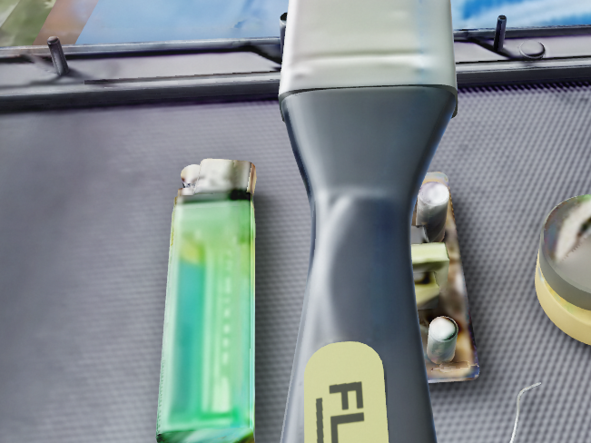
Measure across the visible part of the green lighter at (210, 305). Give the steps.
Physical span ≈ 2.3 cm
Endpoints: (165, 305), (255, 305)
Apparent span = 255 − 165 = 90 px
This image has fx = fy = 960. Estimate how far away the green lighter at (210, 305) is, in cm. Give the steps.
Depth = focal length × physical span ÷ apparent span = 960 × 2.3 ÷ 90 = 24.5 cm
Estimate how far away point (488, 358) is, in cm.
25.9
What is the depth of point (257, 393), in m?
0.25
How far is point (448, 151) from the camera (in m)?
0.31
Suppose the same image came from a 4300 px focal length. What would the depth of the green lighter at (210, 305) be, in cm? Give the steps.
Depth = focal length × physical span ÷ apparent span = 4300 × 2.3 ÷ 90 = 109.9 cm
